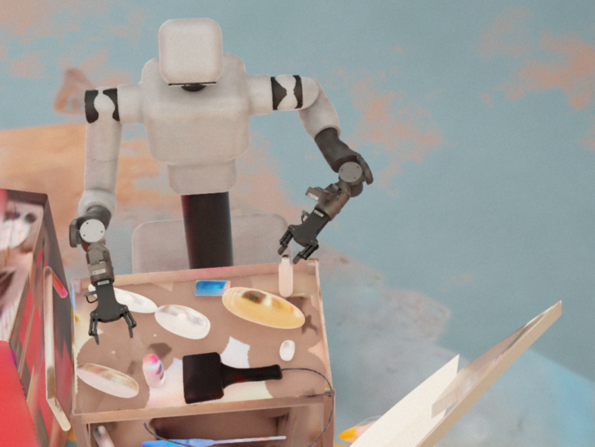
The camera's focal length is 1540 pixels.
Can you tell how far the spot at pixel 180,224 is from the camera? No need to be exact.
4.7 metres

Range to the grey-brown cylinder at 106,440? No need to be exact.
4.0 metres

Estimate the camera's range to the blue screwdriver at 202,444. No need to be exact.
4.0 metres

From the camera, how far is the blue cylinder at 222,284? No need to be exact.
3.9 metres

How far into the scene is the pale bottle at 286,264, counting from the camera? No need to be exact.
3.9 metres

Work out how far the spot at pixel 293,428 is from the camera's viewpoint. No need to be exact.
4.1 metres

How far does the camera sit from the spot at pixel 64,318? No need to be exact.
4.2 metres

